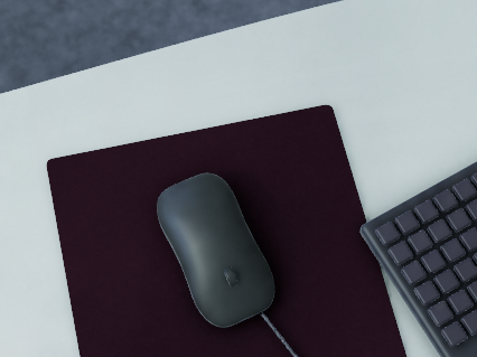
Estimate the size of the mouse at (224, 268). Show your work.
Actual size ≈ 12.7 cm
Endpoints: (184, 180), (247, 318)
Apparent size = sqrt((247 - 184)^2 + (318 - 180)^2) = 152 px
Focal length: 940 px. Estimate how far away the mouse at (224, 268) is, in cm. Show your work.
Distance = focal length * actual size / apparent size = 940 * 12.7 / 152 = 78.5 cm
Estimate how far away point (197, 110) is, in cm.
84.4
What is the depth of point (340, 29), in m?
0.87
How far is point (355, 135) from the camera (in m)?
0.83
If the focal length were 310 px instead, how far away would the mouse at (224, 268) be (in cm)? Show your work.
Distance = focal length * actual size / apparent size = 310 * 12.7 / 152 = 25.9 cm
